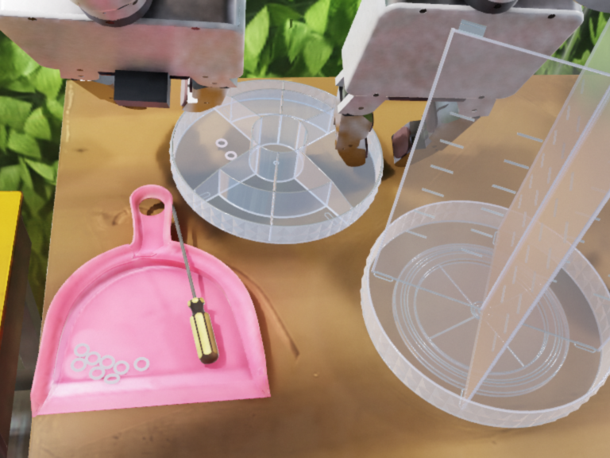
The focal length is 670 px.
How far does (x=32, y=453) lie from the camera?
50.7 centimetres

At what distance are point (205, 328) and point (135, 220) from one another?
13.2 centimetres

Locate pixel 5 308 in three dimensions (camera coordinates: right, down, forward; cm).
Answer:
(-32.0, 8.5, 70.8)

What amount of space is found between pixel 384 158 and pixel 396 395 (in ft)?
0.960

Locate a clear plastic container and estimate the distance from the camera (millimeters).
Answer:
(472, 327), 622 millimeters

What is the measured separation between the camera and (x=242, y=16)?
41.0 centimetres

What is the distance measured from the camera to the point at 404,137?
71.9 centimetres

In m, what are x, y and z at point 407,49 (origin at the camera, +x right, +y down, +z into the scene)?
(0.078, -0.136, 0.515)

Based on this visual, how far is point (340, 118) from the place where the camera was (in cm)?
63.1

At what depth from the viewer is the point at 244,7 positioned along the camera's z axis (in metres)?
0.412

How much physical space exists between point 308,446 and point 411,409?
0.311ft

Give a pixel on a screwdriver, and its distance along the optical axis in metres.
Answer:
(211, 355), 0.559 metres

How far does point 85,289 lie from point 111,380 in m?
0.091

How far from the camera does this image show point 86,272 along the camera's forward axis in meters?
0.592

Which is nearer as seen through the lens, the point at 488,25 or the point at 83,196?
the point at 488,25

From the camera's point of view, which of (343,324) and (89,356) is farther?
(343,324)

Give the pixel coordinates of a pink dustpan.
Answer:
(147,285)

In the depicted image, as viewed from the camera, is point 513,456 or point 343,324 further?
point 343,324

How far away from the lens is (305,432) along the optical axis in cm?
54.6

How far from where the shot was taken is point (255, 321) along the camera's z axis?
1.923ft
